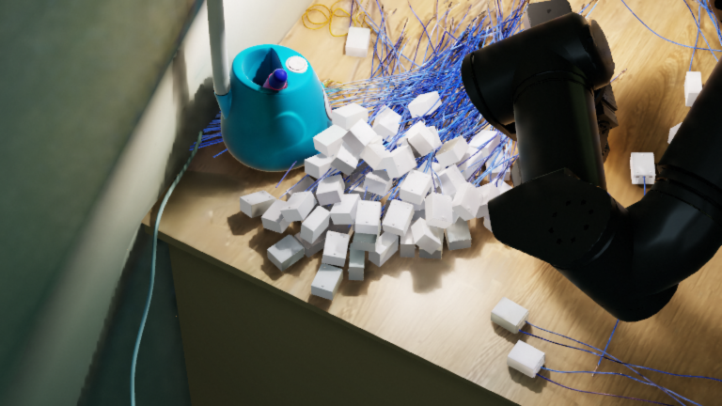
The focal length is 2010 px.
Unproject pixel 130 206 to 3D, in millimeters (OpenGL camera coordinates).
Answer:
(-252, -4, -2194)

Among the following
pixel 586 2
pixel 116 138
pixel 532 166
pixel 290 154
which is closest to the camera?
pixel 532 166

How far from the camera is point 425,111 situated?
2.26m

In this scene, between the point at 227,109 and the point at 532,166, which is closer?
the point at 532,166

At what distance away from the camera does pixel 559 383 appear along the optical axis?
6.906 ft

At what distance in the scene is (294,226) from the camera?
223.1cm

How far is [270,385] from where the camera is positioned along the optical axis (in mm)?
2426

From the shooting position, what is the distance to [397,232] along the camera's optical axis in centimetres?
218.1

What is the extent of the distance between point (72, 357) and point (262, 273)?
0.762 ft

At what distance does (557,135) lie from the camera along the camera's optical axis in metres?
1.79

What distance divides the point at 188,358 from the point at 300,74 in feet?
1.50

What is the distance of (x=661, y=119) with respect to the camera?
2318 mm

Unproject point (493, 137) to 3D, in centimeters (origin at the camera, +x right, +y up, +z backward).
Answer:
(14.8, 7.3, -224.9)

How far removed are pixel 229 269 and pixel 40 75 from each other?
0.41 meters

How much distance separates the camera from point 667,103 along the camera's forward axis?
2.33 meters

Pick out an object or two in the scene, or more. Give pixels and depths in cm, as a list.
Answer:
- white block (357, 139): 219.1 cm

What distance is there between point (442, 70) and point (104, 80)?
18.36 inches

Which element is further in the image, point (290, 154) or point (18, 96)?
point (290, 154)
